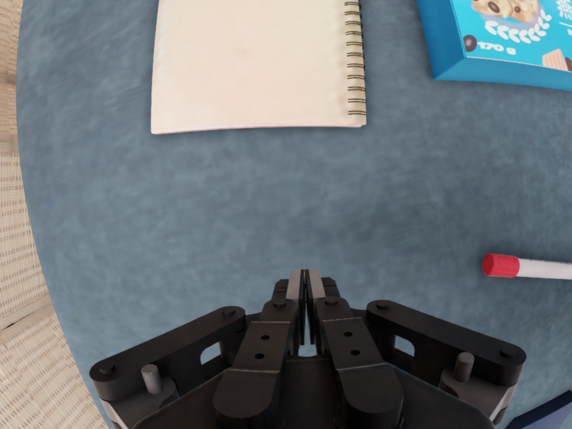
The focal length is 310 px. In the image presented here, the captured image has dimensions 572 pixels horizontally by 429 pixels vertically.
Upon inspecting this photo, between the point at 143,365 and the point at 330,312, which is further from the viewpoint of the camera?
the point at 330,312

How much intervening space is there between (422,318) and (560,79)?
0.229 meters

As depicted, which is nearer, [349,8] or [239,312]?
[239,312]

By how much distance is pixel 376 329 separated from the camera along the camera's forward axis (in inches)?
3.95

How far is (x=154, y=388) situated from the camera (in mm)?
72

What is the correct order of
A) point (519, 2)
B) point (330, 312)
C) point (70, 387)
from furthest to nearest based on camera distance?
point (70, 387), point (519, 2), point (330, 312)

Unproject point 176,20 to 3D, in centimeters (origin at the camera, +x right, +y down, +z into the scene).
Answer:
(-8.5, -14.9, 19.9)

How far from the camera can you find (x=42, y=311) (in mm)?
772

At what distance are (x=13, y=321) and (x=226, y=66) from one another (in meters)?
0.983

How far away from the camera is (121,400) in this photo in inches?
2.67

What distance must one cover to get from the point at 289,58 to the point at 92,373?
0.208m

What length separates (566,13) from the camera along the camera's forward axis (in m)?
0.131

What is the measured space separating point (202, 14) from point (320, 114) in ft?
0.393

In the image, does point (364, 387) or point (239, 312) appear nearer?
point (364, 387)

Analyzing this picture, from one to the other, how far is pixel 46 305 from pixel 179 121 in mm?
1008

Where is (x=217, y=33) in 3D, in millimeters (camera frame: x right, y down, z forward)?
(-50, -132, 199)

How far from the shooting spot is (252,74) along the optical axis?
0.201 m

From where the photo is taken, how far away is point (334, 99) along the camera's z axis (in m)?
0.200

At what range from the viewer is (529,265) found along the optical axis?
0.197 metres

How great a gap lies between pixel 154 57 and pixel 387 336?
0.774ft

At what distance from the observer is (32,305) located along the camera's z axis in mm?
737

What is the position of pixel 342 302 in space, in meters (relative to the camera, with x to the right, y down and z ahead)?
(0.021, 0.032, 0.111)

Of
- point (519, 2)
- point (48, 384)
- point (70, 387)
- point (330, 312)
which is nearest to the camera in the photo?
point (330, 312)
